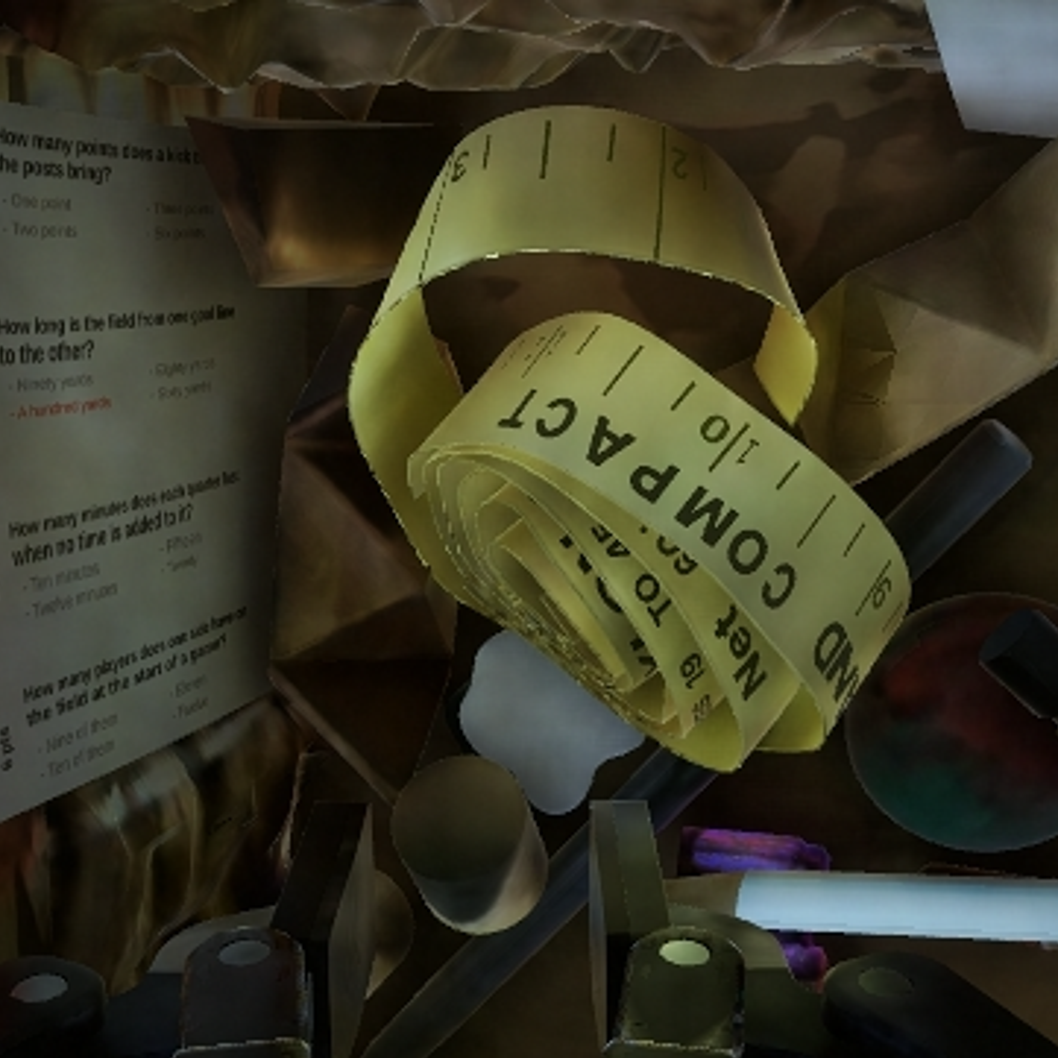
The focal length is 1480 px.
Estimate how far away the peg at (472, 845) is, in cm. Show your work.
True size: about 2.5 cm
Opposite edges: (432, 764), (512, 925)
Size in the image = sqrt((512 - 432)^2 + (925 - 764)^2) = 180 px
Distance from the camera = focal length * true size / size in the image = 1480 * 2.5 / 180 = 20.6 cm
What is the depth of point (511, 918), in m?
0.204
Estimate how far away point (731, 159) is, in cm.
19.1
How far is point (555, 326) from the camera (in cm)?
16.8
